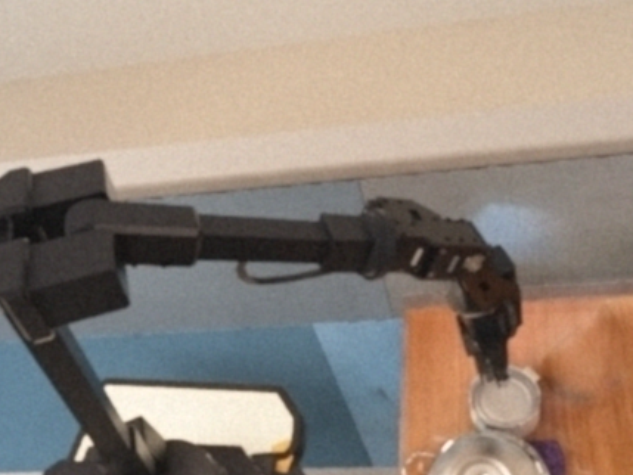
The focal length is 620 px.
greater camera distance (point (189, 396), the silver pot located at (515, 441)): Point (189, 396)
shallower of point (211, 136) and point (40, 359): Point (40, 359)
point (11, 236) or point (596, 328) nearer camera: Point (11, 236)
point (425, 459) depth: 57 cm
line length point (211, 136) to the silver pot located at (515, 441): 198 cm
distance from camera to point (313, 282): 68 cm
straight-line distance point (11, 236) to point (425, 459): 41 cm
